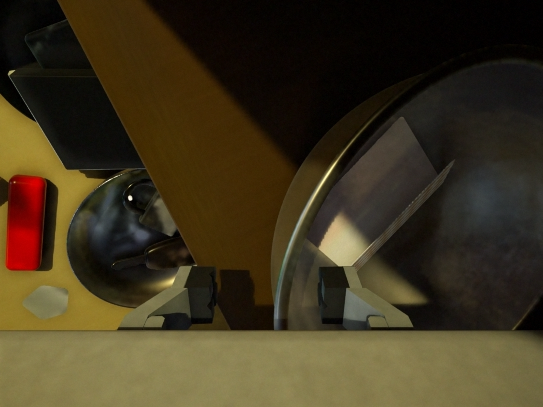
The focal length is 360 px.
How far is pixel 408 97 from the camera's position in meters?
0.12

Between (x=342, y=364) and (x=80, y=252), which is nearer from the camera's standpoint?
(x=342, y=364)

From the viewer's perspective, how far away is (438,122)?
21.4 cm

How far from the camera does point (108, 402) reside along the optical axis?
3.24 inches

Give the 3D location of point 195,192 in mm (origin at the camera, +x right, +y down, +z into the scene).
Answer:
(-39, -6, 186)

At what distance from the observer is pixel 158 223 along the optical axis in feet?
0.99

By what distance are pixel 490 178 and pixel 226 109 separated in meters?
0.18

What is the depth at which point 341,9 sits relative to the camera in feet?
0.59

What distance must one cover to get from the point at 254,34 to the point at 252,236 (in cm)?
10.7

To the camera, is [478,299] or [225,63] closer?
[225,63]

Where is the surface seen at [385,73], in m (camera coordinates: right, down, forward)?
(0.065, -0.074, 0.205)

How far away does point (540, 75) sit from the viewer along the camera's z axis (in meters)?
0.16

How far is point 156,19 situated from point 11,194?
0.18 m

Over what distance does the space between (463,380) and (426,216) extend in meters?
0.18

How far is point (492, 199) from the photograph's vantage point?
23.8 centimetres

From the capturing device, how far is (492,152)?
222 millimetres

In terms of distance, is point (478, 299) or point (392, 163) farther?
point (478, 299)

